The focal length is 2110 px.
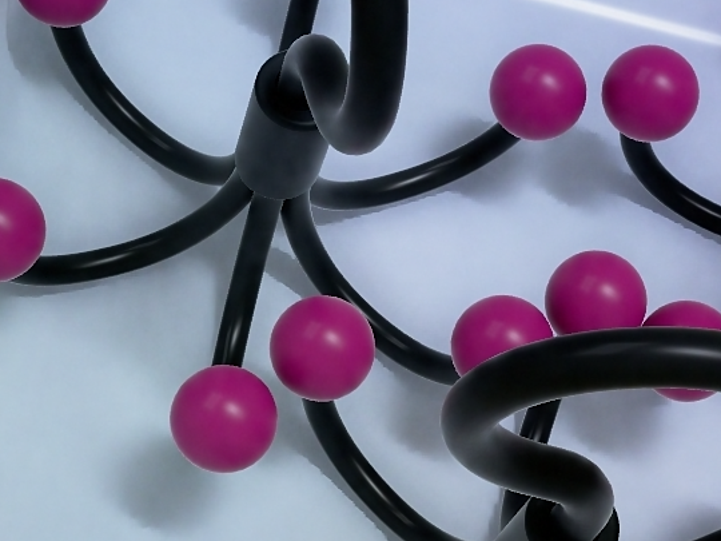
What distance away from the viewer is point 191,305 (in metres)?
0.427

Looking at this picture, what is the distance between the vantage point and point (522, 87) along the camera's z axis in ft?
1.362

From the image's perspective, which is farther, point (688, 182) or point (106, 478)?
point (688, 182)

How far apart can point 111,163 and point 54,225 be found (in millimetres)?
19

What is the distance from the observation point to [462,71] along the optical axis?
46.0 cm

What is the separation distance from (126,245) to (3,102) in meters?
0.037

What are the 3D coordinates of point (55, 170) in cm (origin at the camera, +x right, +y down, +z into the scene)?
(-6.2, -2.0, 43.1)

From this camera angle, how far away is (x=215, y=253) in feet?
1.419

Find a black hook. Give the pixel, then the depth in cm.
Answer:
[291,139], 38.0 cm

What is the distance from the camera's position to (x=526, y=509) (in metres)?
0.355

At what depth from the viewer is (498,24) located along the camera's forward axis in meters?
0.467

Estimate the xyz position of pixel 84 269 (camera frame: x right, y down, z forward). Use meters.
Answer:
(-0.055, 0.000, 0.419)

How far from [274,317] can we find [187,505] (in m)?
0.044

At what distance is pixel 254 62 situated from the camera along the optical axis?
1.483 ft

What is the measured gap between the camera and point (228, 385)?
37.3 cm

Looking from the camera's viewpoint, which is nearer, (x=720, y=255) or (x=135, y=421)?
(x=135, y=421)

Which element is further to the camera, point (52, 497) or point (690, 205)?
point (690, 205)

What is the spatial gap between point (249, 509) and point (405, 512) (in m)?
0.031
